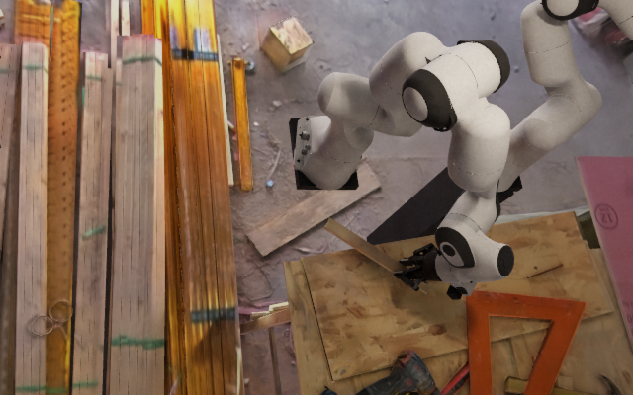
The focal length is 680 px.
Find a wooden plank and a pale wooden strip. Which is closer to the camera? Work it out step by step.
Wooden plank: at (298, 216), depth ≈ 266.5 cm
Pale wooden strip: at (382, 259), depth ≈ 173.9 cm
Comparison: 173.9 < 266.5
Closer: pale wooden strip
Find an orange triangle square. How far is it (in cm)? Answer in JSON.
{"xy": [544, 363], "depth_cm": 178.8}
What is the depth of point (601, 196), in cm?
209.9
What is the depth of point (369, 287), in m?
1.749
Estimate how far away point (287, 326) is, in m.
2.493
